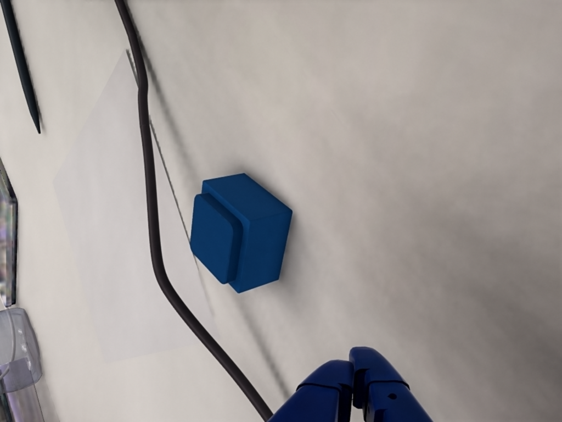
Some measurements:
- the black cable at [153, 205] camera range: 22.4 centimeters.
- the pen L-R distance from jaws: 20.5 centimeters left.
- remaining stroke from the fingertips to the blue block: 7.1 centimeters.
- fingers to the pen forward along the gripper's pointing direction: 32.0 centimeters.
